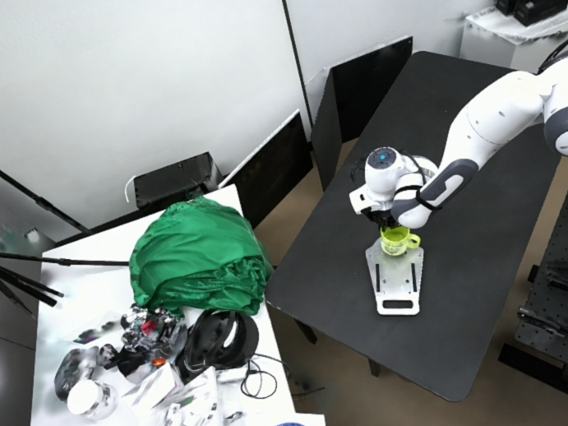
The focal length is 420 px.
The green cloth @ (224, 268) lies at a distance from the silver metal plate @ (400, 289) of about 2 ft.
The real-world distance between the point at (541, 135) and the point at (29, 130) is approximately 7 ft.
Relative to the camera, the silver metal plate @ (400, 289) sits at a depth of 4 ft.
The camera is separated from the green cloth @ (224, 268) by 5 ft.
